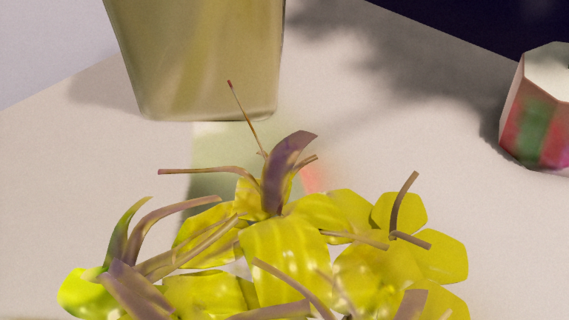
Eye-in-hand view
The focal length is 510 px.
- measured depth of the artificial yellow flowers @ (390, 277): 4.1 inches
- more distant of the spot at (458, 315) / the spot at (55, 54): the spot at (55, 54)
- estimated 3D distance, the spot at (141, 277) to the artificial yellow flowers @ (390, 277): 2.0 inches
